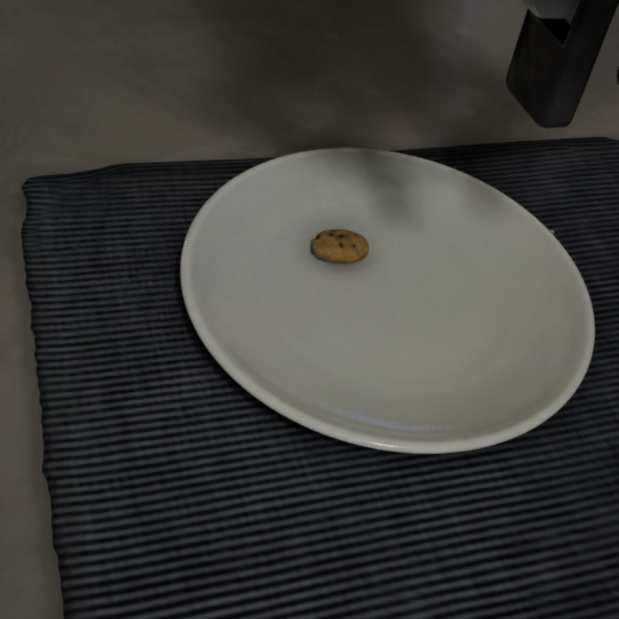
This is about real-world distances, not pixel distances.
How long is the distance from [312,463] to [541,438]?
7.4 centimetres

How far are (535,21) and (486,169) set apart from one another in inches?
6.36

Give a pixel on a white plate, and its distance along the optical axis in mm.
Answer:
(445, 263), 316 mm

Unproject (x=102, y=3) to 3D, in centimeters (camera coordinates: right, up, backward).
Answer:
(-9.8, 14.4, -41.8)

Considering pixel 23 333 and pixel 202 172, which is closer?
pixel 23 333

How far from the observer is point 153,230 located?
1.029 ft

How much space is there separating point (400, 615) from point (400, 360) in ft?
0.269

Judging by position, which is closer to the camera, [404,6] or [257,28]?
[257,28]

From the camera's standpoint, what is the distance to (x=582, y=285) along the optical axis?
0.305 meters

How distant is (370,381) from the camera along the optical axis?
0.273 metres

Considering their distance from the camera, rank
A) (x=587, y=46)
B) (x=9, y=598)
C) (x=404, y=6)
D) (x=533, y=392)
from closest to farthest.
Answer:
(x=587, y=46) → (x=9, y=598) → (x=533, y=392) → (x=404, y=6)

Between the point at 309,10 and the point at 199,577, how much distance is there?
1.004ft

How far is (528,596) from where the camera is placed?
23.8 centimetres

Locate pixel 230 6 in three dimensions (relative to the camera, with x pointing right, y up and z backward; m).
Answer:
(-0.039, 0.149, -0.433)

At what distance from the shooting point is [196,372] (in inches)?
10.75

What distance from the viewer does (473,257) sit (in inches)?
12.59

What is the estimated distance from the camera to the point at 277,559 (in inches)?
9.24

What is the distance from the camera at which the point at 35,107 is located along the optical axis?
0.356 m
